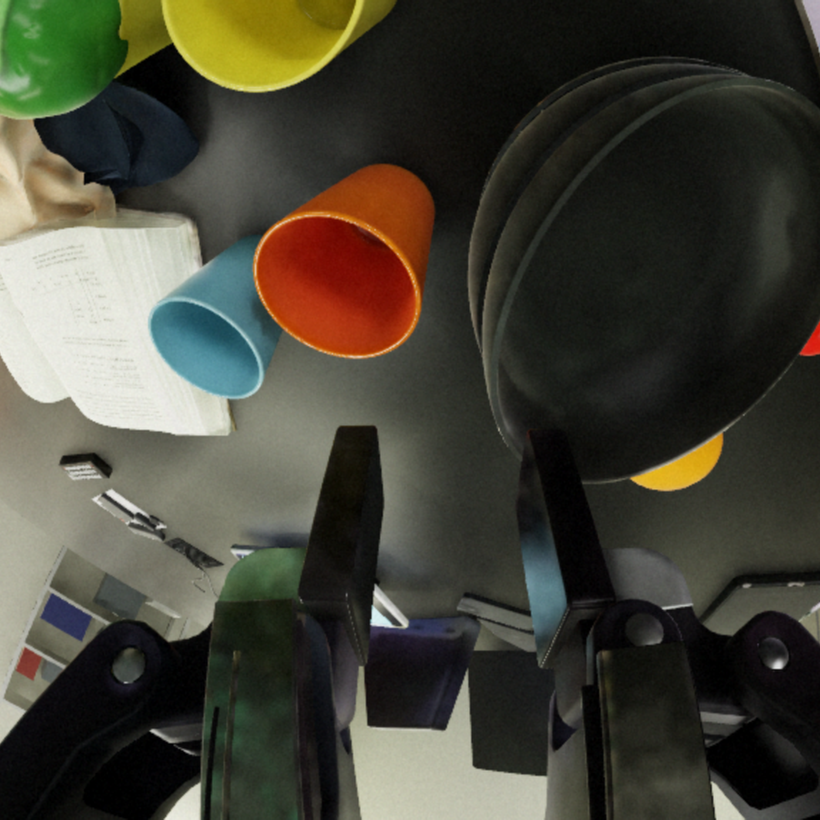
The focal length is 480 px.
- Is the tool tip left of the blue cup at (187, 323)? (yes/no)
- no
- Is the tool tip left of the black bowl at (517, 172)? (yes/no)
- yes
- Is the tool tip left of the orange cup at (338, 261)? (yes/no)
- no
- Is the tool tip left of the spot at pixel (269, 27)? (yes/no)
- no
